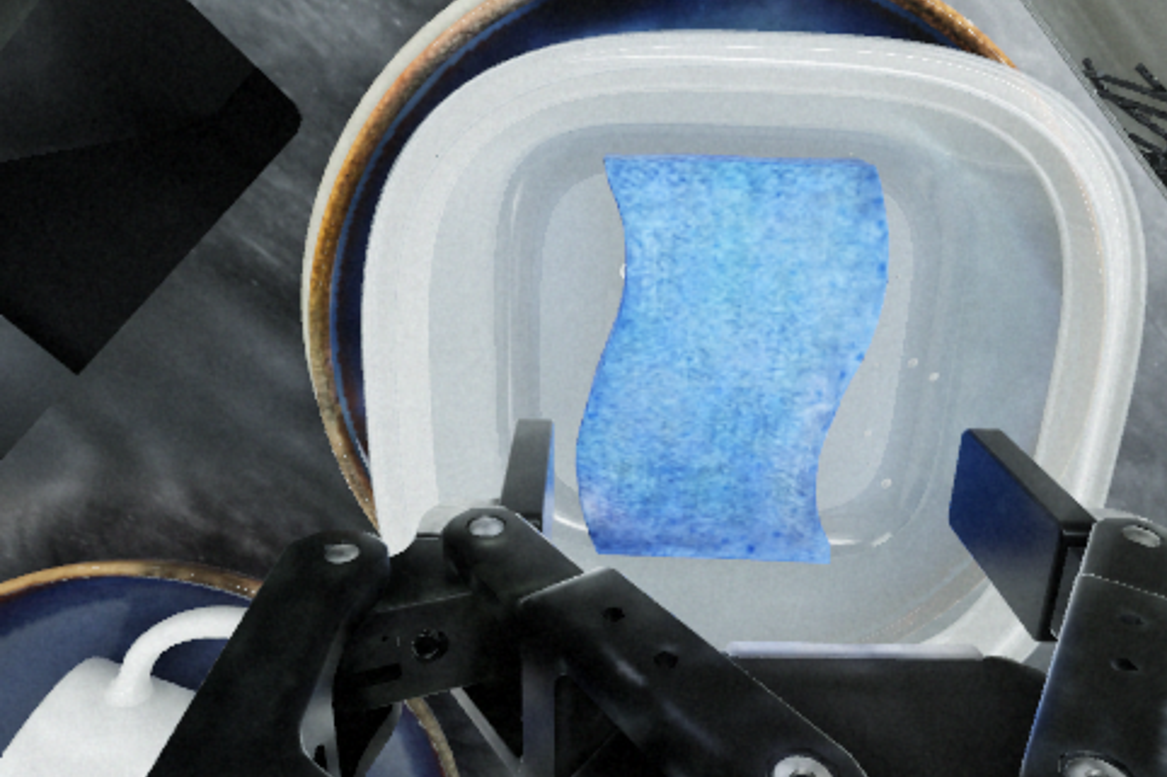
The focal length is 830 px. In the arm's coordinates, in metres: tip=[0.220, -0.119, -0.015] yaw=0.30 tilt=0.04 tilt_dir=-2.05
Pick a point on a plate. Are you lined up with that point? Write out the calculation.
Plate: at (391, 78)
Going straight down, the gripper lands at: (719, 353)
Error right in the picture ≈ -0.088 m
Error up in the picture ≈ 0.068 m
Picture right, in the arm's axes = (cos(yaw), sin(yaw)) = (cos(0.30), sin(0.30)) = (0.955, 0.296)
Picture up, in the arm's axes = (-sin(yaw), cos(yaw)) = (-0.296, 0.955)
Move = error right × picture right + error up × picture up = -0.088 × (0.955, 0.296) + 0.068 × (-0.296, 0.955) = (-0.104, 0.039) m
Target = tip + move = (0.220, -0.119) + (-0.104, 0.039) = (0.116, -0.080) m
Distance to move = √((-0.104)² + 0.039²) = 0.111 m
Lined up (within 0.02 m)? 0.111 ≥ 0.02, so no
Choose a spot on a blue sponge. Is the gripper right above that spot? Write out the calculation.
Blue sponge: at (667, 449)
Going straight down, the gripper lands at: (719, 353)
Error right in the picture ≈ -0.013 m
Error up in the picture ≈ -0.028 m
Picture right, in the arm's axes = (cos(yaw), sin(yaw)) = (cos(0.30), sin(0.30)) = (0.955, 0.296)
Picture up, in the arm's axes = (-sin(yaw), cos(yaw)) = (-0.296, 0.955)
Move = error right × picture right + error up × picture up = -0.013 × (0.955, 0.296) + (-0.028) × (-0.296, 0.955) = (-0.004, -0.031) m
Target = tip + move = (0.220, -0.119) + (-0.004, -0.031) = (0.216, -0.150) m
Distance to move = √((-0.004)² + (-0.031)²) = 0.031 m
Lined up (within 0.02 m)? 0.031 ≥ 0.02, so no
